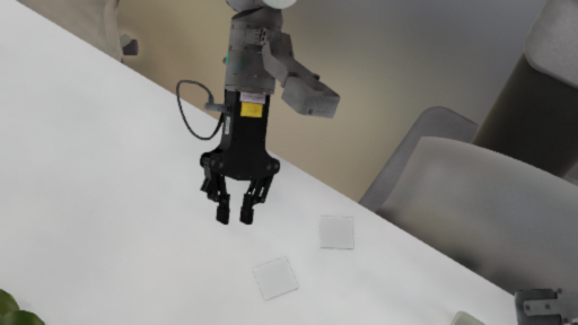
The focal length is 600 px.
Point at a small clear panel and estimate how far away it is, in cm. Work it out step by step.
Pixel: (271, 283)
Edges: (258, 285), (292, 271)
Span in the image = √((292 − 258)² + (285 − 271)²) = 37 px
Real span ≈ 4.9 cm
Distance = focal length × real span / span in the image = 600 × 4.9 / 37 = 79.5 cm
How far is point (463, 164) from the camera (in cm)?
78.9
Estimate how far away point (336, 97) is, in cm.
55.7
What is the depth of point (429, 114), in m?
1.554
